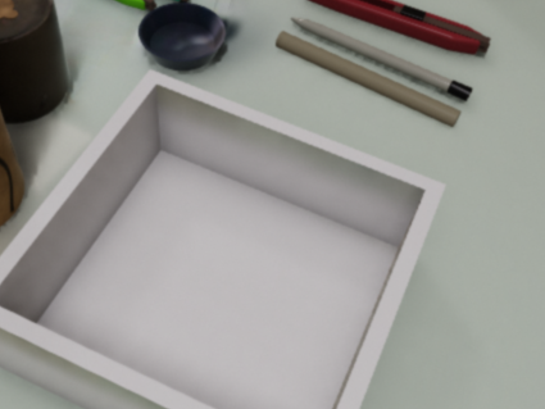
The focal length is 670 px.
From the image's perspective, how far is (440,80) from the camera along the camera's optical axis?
44.9cm

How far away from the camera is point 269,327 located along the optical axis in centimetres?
33.0

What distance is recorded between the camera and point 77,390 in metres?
0.28

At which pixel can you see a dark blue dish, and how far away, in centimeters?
[173, 26], 46.6 centimeters

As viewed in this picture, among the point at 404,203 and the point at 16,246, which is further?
the point at 404,203

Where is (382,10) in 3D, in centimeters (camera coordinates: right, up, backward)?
(7.6, 13.3, -48.1)

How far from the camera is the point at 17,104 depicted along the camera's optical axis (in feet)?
1.28

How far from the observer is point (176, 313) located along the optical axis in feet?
1.08

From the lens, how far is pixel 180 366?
31.3 centimetres

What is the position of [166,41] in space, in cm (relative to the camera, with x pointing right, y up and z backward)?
(-7.1, 10.8, -45.6)

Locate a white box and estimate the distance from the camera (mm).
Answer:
(246, 240), 360 mm

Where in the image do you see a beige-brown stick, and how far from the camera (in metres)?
(395,95), 0.439 metres

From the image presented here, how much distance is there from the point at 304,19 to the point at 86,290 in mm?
250

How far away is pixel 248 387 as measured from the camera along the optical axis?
31.0 cm

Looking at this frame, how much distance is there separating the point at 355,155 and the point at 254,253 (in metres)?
0.07

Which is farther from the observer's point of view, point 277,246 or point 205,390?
point 277,246

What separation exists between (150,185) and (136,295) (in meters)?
0.07

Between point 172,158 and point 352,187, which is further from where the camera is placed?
point 172,158

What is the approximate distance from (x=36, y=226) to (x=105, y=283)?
0.06m

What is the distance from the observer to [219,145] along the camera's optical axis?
0.37m
